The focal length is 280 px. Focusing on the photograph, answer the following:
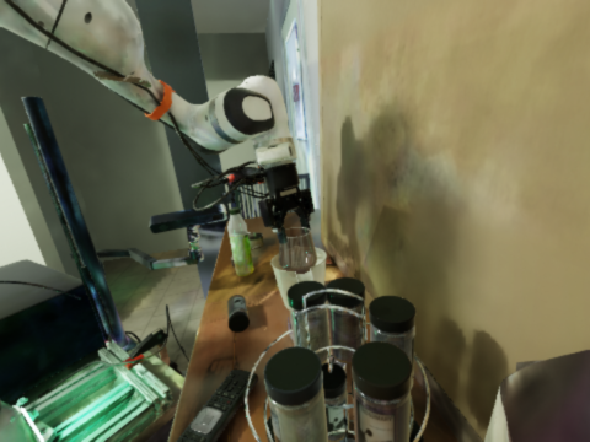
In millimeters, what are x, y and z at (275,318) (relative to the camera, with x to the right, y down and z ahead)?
(-40, 229, 656)

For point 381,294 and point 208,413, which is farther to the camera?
point 381,294

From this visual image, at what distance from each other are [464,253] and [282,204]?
1.257 feet

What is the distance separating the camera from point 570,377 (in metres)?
0.16

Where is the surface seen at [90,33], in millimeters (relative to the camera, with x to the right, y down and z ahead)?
(-244, -226, 356)

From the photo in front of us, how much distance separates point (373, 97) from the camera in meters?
0.52

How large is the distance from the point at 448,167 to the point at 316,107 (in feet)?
3.95

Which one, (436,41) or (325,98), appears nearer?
(436,41)

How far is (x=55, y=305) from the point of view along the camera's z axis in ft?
2.34

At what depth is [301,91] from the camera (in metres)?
1.65

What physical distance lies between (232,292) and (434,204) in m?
0.60

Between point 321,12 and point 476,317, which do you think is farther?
point 321,12

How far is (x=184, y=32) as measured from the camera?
149.4 cm

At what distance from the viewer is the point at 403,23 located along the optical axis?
40.1 centimetres

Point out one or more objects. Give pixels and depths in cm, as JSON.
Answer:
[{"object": "clear drinking glass", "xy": [295, 254], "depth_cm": 62.1}, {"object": "rosemary jar", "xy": [368, 427], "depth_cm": 20.5}, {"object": "green container", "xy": [242, 238], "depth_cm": 84.3}, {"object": "glass spice jar", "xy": [300, 427], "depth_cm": 20.3}]

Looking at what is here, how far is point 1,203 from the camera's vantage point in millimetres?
1597

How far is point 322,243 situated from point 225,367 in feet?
1.98

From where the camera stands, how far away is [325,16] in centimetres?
78.7
